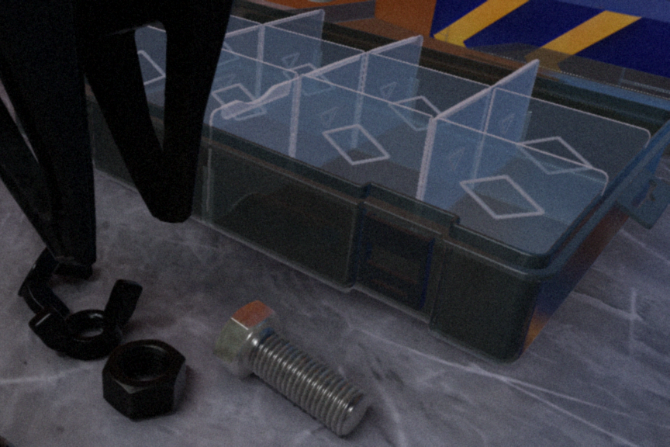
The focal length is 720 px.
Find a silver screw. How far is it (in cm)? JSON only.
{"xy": [322, 386], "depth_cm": 22.3}
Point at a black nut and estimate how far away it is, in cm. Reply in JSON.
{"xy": [126, 396], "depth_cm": 22.1}
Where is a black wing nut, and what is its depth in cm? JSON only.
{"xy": [66, 342], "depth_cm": 24.6}
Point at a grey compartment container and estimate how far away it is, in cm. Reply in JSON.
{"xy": [464, 206], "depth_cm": 31.2}
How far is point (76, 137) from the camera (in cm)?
17.7
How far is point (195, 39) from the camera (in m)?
0.20
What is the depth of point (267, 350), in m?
0.23
